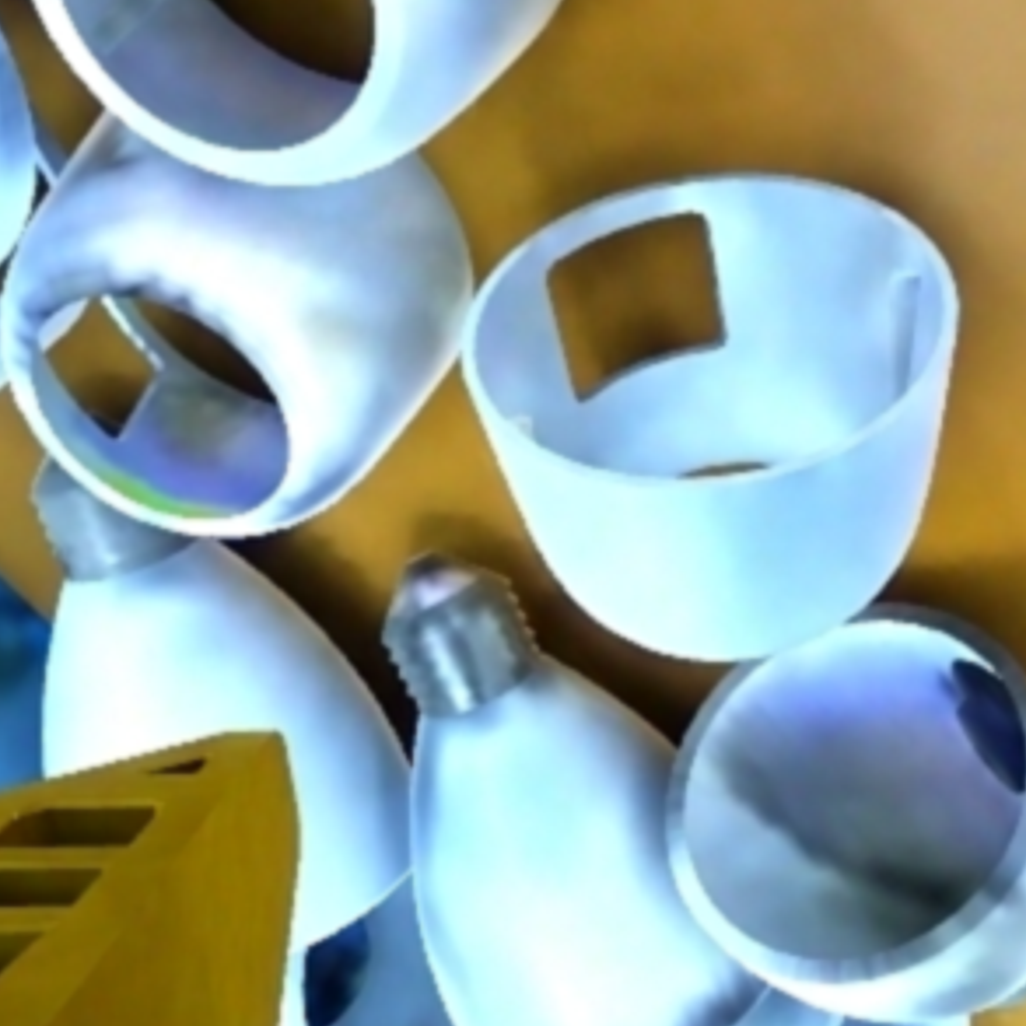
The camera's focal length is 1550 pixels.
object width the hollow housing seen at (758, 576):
6 cm
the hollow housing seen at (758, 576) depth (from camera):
20 cm
